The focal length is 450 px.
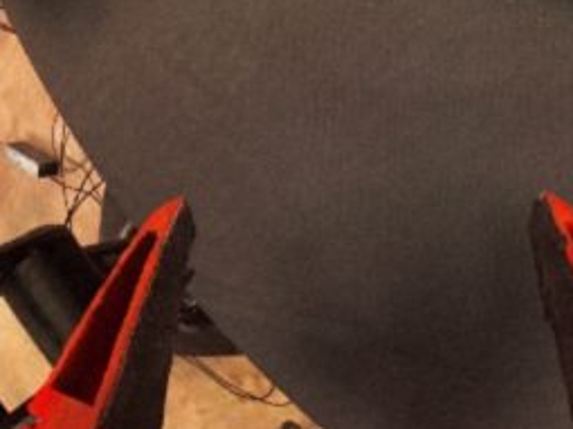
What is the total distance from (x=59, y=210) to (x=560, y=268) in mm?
1623

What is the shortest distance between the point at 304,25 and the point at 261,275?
111 millimetres

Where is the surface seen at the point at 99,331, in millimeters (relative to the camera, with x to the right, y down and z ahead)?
(-39, 25, 88)

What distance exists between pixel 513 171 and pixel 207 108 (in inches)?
5.22

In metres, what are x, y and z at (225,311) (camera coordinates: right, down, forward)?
(-0.030, 0.048, 0.217)

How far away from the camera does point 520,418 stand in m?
0.185

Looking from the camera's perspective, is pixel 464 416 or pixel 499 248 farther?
pixel 464 416

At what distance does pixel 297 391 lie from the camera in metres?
0.217

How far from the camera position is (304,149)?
184 millimetres

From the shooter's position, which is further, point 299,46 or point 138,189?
point 138,189

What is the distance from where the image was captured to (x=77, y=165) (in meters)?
1.352

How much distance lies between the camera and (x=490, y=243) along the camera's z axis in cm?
16.9

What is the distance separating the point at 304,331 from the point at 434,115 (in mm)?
114

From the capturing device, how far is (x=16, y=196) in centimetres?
153.3

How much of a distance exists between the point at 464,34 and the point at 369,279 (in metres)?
0.109

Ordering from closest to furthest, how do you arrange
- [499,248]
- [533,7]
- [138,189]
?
[533,7]
[499,248]
[138,189]

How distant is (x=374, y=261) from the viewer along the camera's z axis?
187mm

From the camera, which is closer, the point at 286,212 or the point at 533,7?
the point at 533,7

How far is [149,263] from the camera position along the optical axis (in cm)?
9.5

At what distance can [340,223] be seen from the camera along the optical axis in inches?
7.36

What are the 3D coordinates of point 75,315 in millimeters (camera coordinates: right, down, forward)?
(-233, 117, 453)

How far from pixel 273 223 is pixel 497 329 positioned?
0.109m

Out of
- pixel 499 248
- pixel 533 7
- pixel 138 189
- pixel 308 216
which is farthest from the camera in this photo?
pixel 138 189
